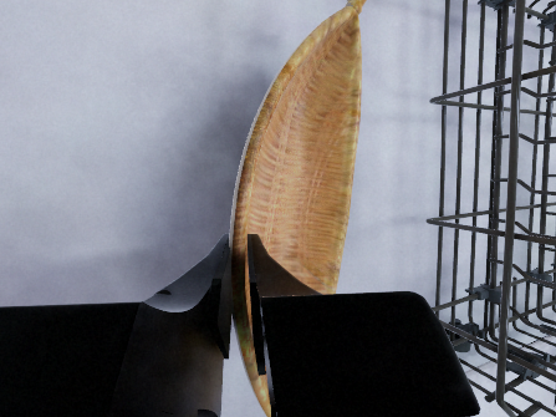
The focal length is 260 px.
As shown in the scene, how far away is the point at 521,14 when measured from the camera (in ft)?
0.607

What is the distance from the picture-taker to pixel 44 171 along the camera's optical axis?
141 millimetres

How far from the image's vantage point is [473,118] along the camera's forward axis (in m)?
0.346

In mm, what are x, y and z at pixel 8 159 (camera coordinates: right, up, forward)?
(-158, 28, 132)

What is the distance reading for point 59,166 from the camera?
14.5 cm

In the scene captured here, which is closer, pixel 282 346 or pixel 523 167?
pixel 282 346

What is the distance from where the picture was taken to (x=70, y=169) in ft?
0.485

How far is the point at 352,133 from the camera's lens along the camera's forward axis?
189 millimetres

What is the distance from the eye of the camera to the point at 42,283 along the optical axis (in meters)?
0.149

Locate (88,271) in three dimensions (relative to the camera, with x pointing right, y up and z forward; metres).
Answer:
(-0.126, -0.041, 0.161)

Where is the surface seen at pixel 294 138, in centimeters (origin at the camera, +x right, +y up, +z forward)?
(0.8, 4.9, 18.2)

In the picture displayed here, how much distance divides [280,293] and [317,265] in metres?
0.123

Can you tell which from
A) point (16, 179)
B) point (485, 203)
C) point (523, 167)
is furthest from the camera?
point (523, 167)

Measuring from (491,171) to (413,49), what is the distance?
0.156m

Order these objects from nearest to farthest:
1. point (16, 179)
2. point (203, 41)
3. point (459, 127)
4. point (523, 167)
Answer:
point (16, 179) < point (203, 41) < point (459, 127) < point (523, 167)

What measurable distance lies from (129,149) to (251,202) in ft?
0.297

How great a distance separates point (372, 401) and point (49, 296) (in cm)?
20.0

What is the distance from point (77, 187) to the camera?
151 millimetres

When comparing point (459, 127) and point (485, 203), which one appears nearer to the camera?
point (459, 127)

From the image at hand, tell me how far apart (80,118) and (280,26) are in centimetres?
16.7

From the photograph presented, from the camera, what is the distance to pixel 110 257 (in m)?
0.166

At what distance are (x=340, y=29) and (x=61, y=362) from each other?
0.618 ft

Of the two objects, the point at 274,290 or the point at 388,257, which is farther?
the point at 388,257
